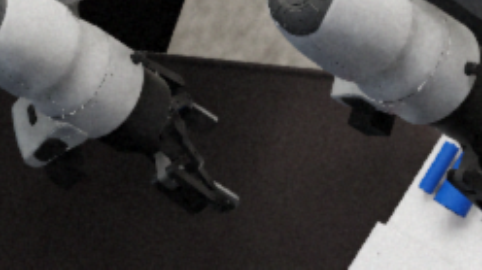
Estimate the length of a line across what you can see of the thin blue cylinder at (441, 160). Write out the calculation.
Actual size ≈ 5.1 cm
Opposite edges: (423, 191), (453, 143)
Size in pixels = √((453 - 423)² + (191 - 143)²) = 57 px
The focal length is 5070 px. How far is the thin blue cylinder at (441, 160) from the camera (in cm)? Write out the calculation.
Depth = focal length · actual size / size in pixels = 5070 · 5.1 / 57 = 453.6 cm
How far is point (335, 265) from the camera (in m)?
4.621
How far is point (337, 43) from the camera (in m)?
3.869
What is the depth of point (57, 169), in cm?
437.8
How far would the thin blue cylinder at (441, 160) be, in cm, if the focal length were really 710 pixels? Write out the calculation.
Depth = focal length · actual size / size in pixels = 710 · 5.1 / 57 = 63.5 cm
